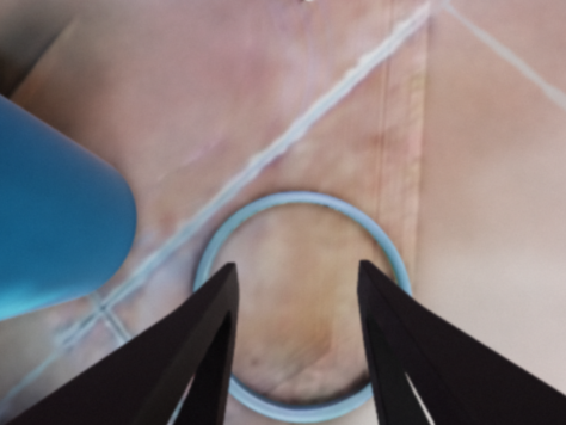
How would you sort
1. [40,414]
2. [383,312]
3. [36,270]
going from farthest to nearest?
[36,270] > [383,312] > [40,414]

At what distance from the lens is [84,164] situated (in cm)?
37.6

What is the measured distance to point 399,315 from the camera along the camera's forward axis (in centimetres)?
7.6

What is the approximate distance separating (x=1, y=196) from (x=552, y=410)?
31.6 centimetres

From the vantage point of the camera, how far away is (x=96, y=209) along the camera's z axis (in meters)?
0.378

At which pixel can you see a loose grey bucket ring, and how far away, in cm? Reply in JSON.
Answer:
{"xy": [320, 199], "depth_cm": 43.7}

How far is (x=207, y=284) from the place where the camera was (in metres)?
0.096

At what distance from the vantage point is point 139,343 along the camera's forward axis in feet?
0.228

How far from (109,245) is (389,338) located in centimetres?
40.0

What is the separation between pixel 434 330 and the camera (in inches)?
2.73

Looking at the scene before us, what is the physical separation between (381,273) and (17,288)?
1.073 feet

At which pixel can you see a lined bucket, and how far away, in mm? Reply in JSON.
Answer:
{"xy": [42, 227], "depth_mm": 303}

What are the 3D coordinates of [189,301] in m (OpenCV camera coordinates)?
(-0.022, 0.021, 0.087)

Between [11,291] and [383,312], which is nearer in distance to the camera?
[383,312]

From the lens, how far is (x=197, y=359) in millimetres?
77

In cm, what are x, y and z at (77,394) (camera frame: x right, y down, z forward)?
(-3.0, 2.7, 5.6)

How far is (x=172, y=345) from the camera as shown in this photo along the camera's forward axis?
0.068m

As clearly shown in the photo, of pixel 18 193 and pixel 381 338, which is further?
pixel 18 193
